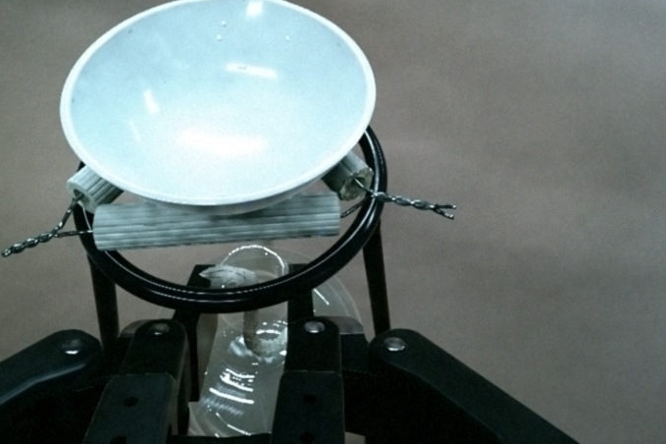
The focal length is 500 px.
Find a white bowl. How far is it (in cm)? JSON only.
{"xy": [274, 81], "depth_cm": 13.4}
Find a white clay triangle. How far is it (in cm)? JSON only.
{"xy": [114, 218], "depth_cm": 11.0}
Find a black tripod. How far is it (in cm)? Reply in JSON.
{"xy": [139, 281], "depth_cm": 10.9}
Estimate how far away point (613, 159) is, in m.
0.32
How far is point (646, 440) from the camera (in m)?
0.21
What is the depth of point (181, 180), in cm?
11.5
